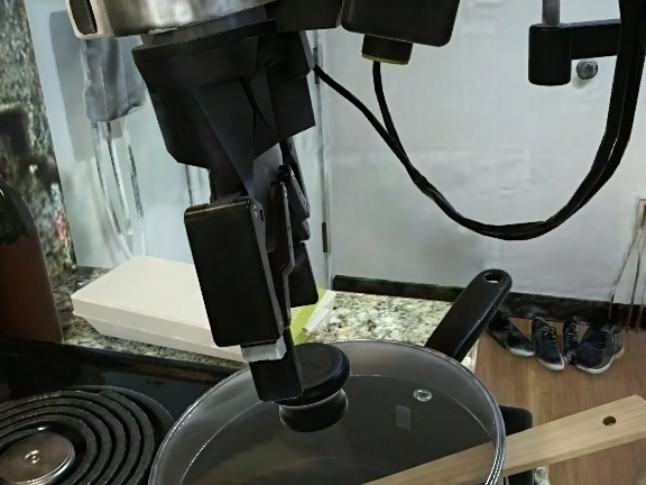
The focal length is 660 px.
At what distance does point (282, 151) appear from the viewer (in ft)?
1.179

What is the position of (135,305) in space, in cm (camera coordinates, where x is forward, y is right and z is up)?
(76.6, -22.0, -7.4)

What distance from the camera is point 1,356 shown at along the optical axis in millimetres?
705

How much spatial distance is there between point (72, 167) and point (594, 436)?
35.89 inches

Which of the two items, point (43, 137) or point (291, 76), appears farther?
point (43, 137)

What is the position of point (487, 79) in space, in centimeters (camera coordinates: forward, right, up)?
(217.7, 53.6, 53.3)

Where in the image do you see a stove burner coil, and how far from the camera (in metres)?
[56, 456], 0.537 metres

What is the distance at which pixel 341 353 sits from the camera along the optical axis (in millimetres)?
366

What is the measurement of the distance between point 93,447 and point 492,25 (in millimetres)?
1924

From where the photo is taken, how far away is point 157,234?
4.327 ft

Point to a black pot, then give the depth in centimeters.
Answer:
[473,300], 56.1 centimeters

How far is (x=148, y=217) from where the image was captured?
128.2 centimetres

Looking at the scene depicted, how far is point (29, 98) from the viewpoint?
87.9 cm

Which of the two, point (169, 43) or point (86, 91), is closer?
point (169, 43)

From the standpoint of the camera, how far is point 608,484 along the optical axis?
5.630ft

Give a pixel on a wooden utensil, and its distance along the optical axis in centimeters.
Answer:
[626,418], 36.2 centimeters

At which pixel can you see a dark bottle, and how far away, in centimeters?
(5, 222), 71.7 centimeters

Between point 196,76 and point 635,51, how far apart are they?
169 mm

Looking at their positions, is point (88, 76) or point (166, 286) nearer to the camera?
point (166, 286)

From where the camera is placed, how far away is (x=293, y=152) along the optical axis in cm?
37.0

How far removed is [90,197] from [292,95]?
900 millimetres
